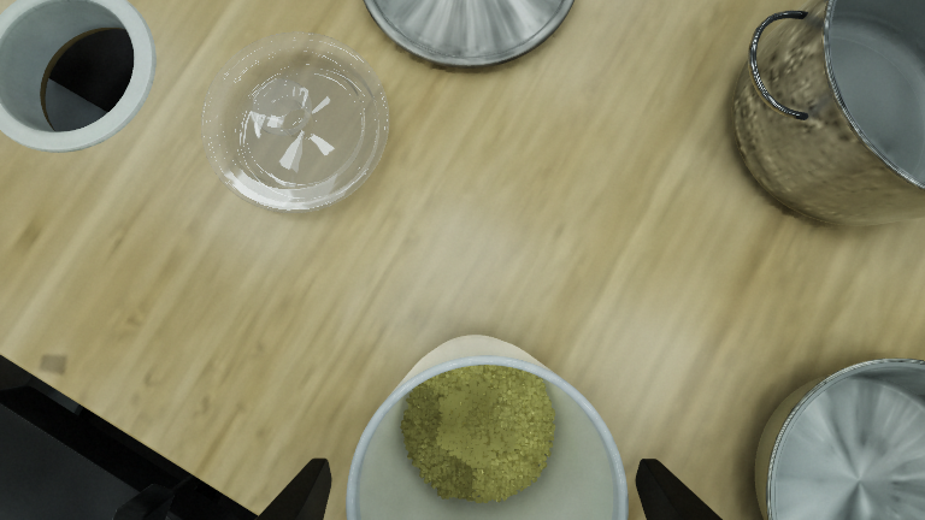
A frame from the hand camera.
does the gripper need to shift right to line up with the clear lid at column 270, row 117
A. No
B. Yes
A
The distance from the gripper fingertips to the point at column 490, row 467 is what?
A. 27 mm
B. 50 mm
B
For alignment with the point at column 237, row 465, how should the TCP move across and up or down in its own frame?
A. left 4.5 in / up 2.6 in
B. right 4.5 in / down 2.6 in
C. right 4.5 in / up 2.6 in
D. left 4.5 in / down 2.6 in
D
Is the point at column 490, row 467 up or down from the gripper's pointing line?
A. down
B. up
A
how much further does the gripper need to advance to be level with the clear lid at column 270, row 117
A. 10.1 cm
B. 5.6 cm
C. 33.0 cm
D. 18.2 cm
A
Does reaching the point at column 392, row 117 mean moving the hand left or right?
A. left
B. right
A
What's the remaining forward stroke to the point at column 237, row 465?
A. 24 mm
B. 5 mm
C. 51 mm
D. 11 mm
C
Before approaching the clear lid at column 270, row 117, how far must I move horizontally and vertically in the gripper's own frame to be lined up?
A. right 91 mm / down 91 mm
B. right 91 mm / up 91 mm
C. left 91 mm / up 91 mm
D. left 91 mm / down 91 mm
C
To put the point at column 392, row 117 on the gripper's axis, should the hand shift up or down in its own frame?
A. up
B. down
A
